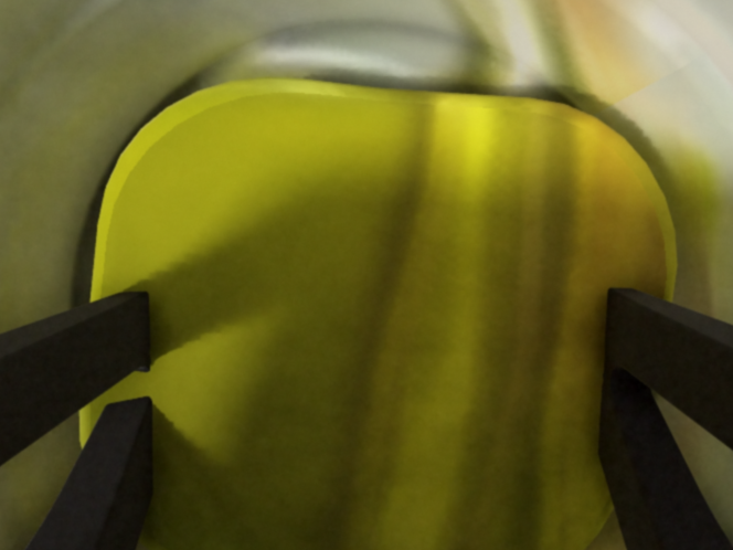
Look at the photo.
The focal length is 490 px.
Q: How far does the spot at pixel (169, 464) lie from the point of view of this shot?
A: 2.9in
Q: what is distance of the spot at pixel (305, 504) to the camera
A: 3.0in
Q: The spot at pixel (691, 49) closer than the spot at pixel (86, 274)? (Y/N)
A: Y
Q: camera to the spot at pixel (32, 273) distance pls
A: 3.2in
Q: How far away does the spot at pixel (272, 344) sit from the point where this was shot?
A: 2.9in
